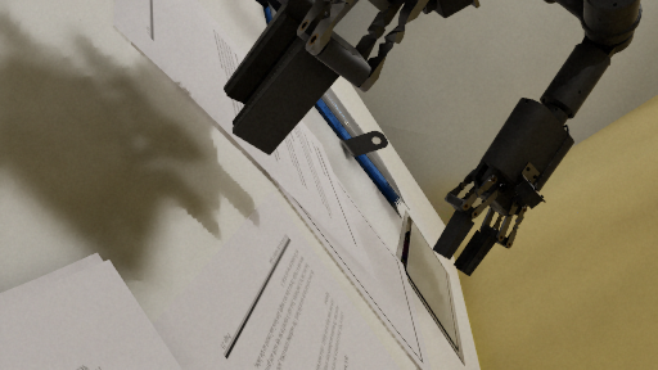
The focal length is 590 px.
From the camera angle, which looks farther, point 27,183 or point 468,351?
point 468,351

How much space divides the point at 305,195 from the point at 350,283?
0.07m

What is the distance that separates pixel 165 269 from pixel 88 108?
7.5 centimetres

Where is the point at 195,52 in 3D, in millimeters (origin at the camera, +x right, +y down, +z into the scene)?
(-95, -95, 420)

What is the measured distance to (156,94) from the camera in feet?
1.02

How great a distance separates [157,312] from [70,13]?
0.16 metres

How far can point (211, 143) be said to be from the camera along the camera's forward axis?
13.52 inches

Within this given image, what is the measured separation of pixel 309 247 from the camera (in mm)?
389

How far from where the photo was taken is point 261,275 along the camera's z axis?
0.953 ft

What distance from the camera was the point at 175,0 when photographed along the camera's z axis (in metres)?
0.46

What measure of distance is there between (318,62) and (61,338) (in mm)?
167

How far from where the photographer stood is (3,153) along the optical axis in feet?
0.57

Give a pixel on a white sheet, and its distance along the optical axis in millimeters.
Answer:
(386,294), 506 millimeters

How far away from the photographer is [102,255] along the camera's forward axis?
18.8cm

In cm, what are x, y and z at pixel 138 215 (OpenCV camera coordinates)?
(-7.2, 1.1, 22.3)

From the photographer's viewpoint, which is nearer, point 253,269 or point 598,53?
point 253,269

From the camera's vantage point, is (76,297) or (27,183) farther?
(27,183)

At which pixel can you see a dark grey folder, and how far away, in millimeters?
(365, 157), 867 millimeters

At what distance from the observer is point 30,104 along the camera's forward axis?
0.664 ft
